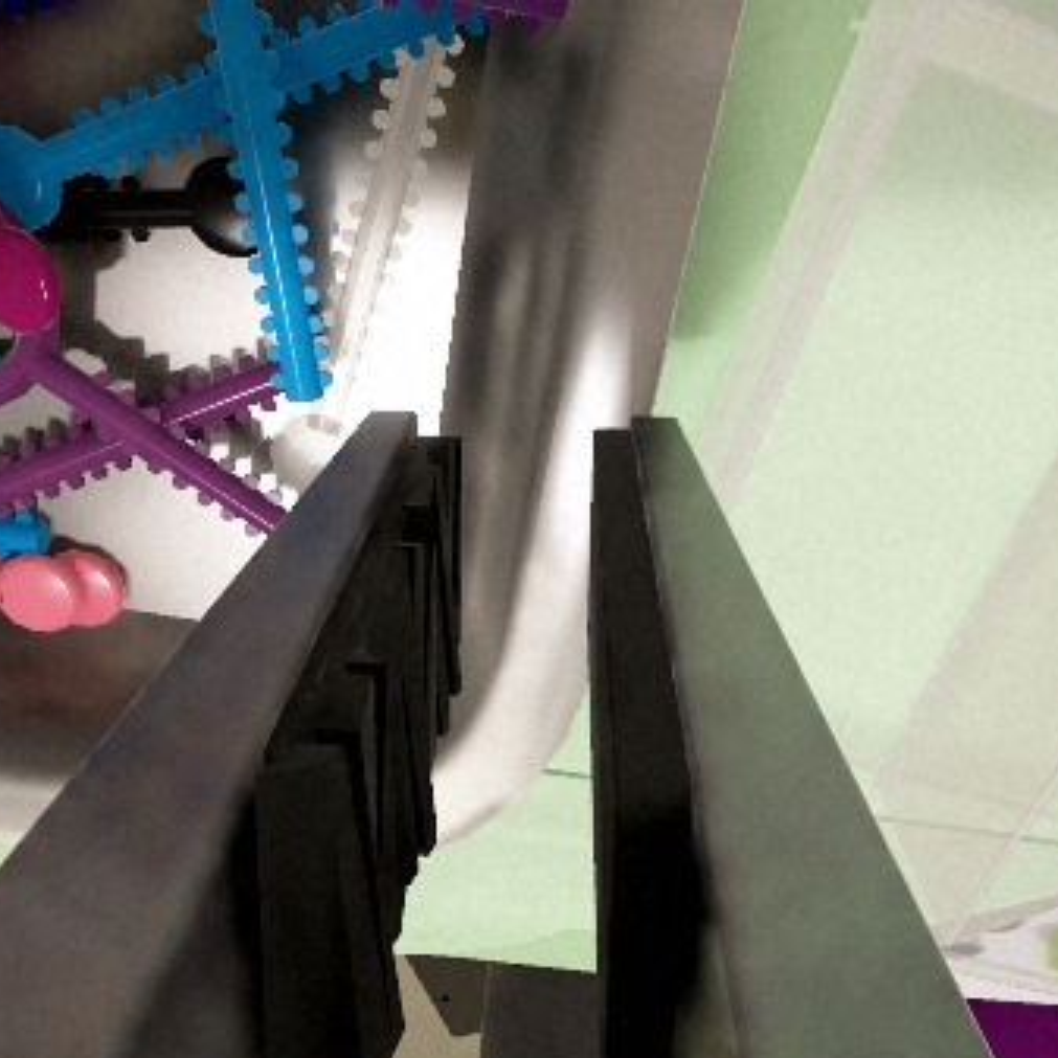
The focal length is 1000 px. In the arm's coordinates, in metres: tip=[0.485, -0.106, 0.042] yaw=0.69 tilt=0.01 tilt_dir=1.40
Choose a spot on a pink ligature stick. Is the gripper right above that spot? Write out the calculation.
Pink ligature stick: pixel (42, 604)
Spot straight below the gripper: (532, 437)
Gap right in the picture ~ -0.065 m
Gap up in the picture ~ -0.030 m
Picture right, in the arm's axes = (cos(yaw), sin(yaw)) = (cos(0.69), sin(0.69)) = (0.771, 0.637)
Picture up, in the arm's axes = (-sin(yaw), cos(yaw)) = (-0.637, 0.771)
Move = gap right * picture right + gap up * picture up = -0.065 * (0.771, 0.637) + (-0.030) * (-0.637, 0.771) = (-0.031, -0.065) m
New position = tip + move = (0.485, -0.106) + (-0.031, -0.065) = (0.454, -0.171) m
Distance to move = sqrt((-0.031)**2 + (-0.065)**2) = 0.072 m
Lined up (within 0.02 m)? 0.072 >= 0.02, so no
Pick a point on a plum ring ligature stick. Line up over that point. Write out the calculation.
Plum ring ligature stick: pixel (4, 485)
Spot straight below the gripper: (532, 437)
Gap right in the picture ~ -0.064 m
Gap up in the picture ~ -0.012 m
Picture right, in the arm's axes = (cos(yaw), sin(yaw)) = (cos(0.69), sin(0.69)) = (0.771, 0.637)
Picture up, in the arm's axes = (-sin(yaw), cos(yaw)) = (-0.637, 0.771)
Move = gap right * picture right + gap up * picture up = -0.064 * (0.771, 0.637) + (-0.012) * (-0.637, 0.771) = (-0.042, -0.050) m
New position = tip + move = (0.485, -0.106) + (-0.042, -0.050) = (0.443, -0.156) m
Distance to move = sqrt((-0.042)**2 + (-0.050)**2) = 0.065 m
Lined up already (within 0.02 m)? 0.065 >= 0.02, so no
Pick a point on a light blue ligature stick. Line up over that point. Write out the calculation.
Light blue ligature stick: pixel (299, 381)
Spot straight below the gripper: (532, 437)
Gap right in the picture ~ -0.027 m
Gap up in the picture ~ 0.002 m
Picture right, in the arm's axes = (cos(yaw), sin(yaw)) = (cos(0.69), sin(0.69)) = (0.771, 0.637)
Picture up, in the arm's axes = (-sin(yaw), cos(yaw)) = (-0.637, 0.771)
Move = gap right * picture right + gap up * picture up = -0.027 * (0.771, 0.637) + 0.002 * (-0.637, 0.771) = (-0.022, -0.016) m
New position = tip + move = (0.485, -0.106) + (-0.022, -0.016) = (0.463, -0.122) m
Distance to move = sqrt((-0.022)**2 + (-0.016)**2) = 0.027 m
Lined up already (within 0.02 m)? 0.027 >= 0.02, so no
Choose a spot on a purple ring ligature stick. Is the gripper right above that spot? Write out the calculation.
Purple ring ligature stick: pixel (149, 431)
Spot straight below the gripper: (532, 437)
Gap right in the picture ~ -0.045 m
Gap up in the picture ~ -0.004 m
Picture right, in the arm's axes = (cos(yaw), sin(yaw)) = (cos(0.69), sin(0.69)) = (0.771, 0.637)
Picture up, in the arm's axes = (-sin(yaw), cos(yaw)) = (-0.637, 0.771)
Move = gap right * picture right + gap up * picture up = -0.045 * (0.771, 0.637) + (-0.004) * (-0.637, 0.771) = (-0.032, -0.032) m
New position = tip + move = (0.485, -0.106) + (-0.032, -0.032) = (0.453, -0.138) m
Distance to move = sqrt((-0.032)**2 + (-0.032)**2) = 0.045 m
Lined up (within 0.02 m)? 0.045 >= 0.02, so no
